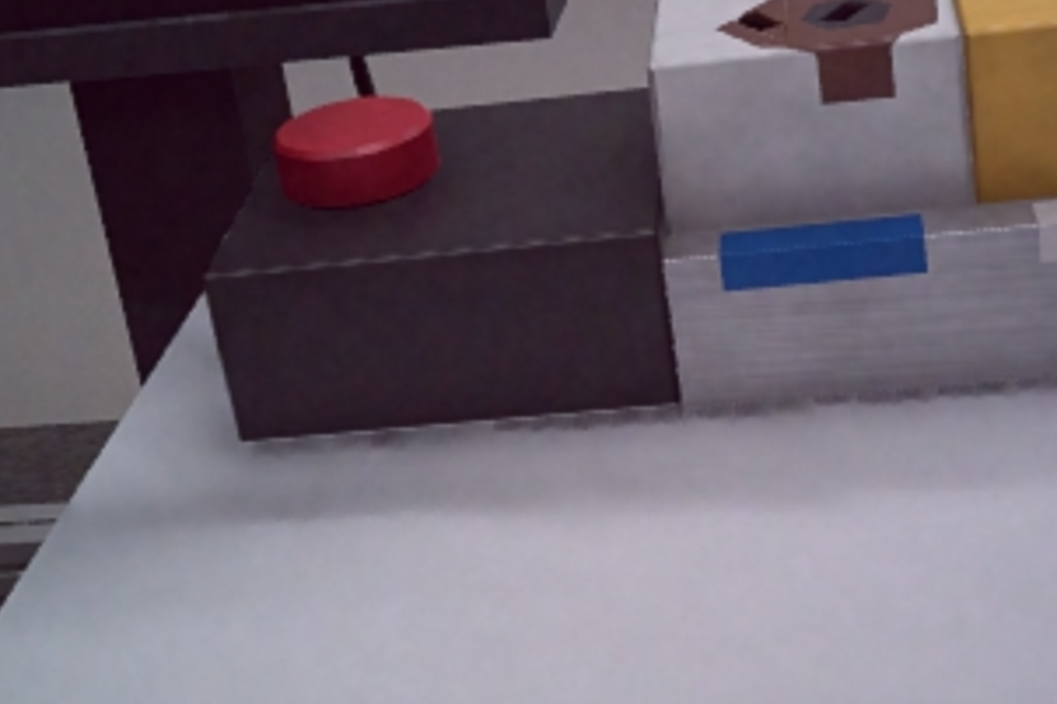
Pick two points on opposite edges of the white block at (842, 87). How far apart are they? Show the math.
Real size ≈ 4.6 cm
Opposite edges: (651, 106), (965, 75)
Size in pixels = √((965 - 651)² + (106 - 75)²) = 316 px
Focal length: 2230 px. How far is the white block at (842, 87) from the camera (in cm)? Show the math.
Depth = focal length × real size / size in pixels = 2230 × 4.6 / 316 = 32.5 cm
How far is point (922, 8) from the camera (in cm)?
33.2
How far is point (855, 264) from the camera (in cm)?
32.6
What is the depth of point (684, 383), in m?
0.336
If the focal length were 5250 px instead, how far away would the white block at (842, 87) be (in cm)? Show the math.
Depth = focal length × real size / size in pixels = 5250 × 4.6 / 316 = 76.4 cm
